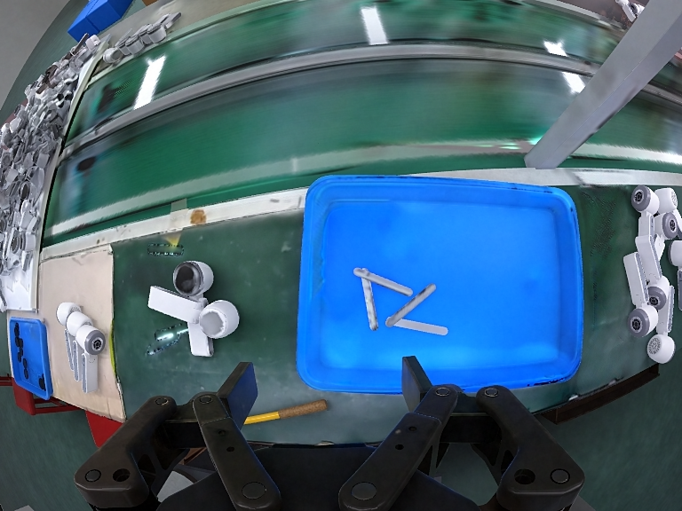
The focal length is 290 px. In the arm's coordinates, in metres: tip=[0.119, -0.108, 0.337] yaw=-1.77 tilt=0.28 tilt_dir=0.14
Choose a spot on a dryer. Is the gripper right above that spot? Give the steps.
Dryer: at (214, 316)
Where the gripper would land: (358, 327)
Offset right in the image ≈ -0.216 m
Offset up in the image ≈ 0.027 m
Image right, in the arm's axes = (cos(yaw), sin(yaw)) = (cos(-1.77), sin(-1.77)) = (-0.198, -0.980)
Image up, in the arm's axes = (-sin(yaw), cos(yaw)) = (0.980, -0.198)
Move = offset right × image right + offset up × image up = -0.216 × (-0.198, -0.980) + 0.027 × (0.980, -0.198) = (0.069, 0.206) m
Target = tip + move = (0.119, -0.108) + (0.069, 0.206) = (0.188, 0.098) m
Distance to move = √(0.069² + 0.206²) = 0.217 m
Lined up (within 0.02 m)? 0.217 ≥ 0.02, so no
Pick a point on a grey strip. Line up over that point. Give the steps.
Grey strip: at (424, 294)
Where the gripper would land: (358, 327)
Offset right in the image ≈ 0.107 m
Offset up in the image ≈ 0.046 m
Image right, in the arm's axes = (cos(yaw), sin(yaw)) = (cos(-1.77), sin(-1.77)) = (-0.198, -0.980)
Image up, in the arm's axes = (-sin(yaw), cos(yaw)) = (0.980, -0.198)
Move = offset right × image right + offset up × image up = 0.107 × (-0.198, -0.980) + 0.046 × (0.980, -0.198) = (0.024, -0.114) m
Target = tip + move = (0.119, -0.108) + (0.024, -0.114) = (0.143, -0.222) m
Distance to move = √(0.024² + (-0.114)²) = 0.116 m
Already lined up (within 0.02 m)? 0.116 ≥ 0.02, so no
